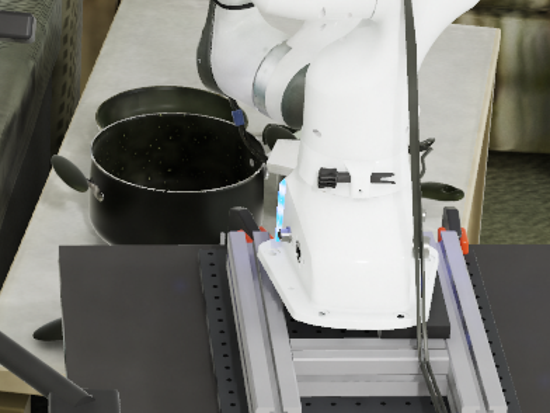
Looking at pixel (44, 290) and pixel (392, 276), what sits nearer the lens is pixel (392, 276).
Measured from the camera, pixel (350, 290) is 3.56 m away.
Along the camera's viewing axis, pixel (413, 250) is 3.61 m out.
